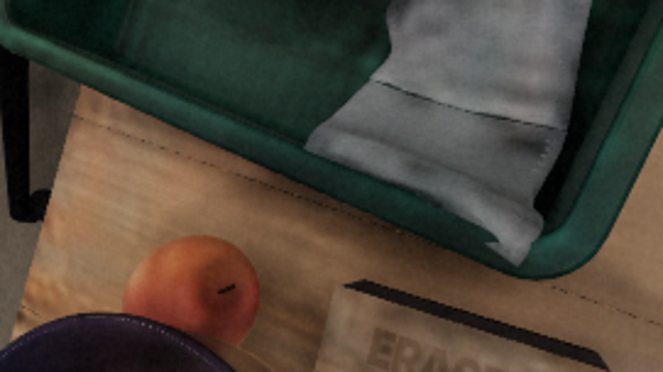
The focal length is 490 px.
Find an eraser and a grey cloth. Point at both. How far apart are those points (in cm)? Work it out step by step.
Eraser: at (373, 368), depth ≈ 23.6 cm
Grey cloth: at (424, 123), depth ≈ 24.3 cm
Gap in the image plane ≈ 12.2 cm
Depth gap = 24.3 - 23.6 = 0.7 cm
Straight-line distance = √(gap in the image plane² + depth gap²) = √(12.2² + 0.7²) = 12.2 cm
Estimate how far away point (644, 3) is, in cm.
23.2
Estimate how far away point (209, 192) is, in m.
0.317
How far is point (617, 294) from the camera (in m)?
0.239
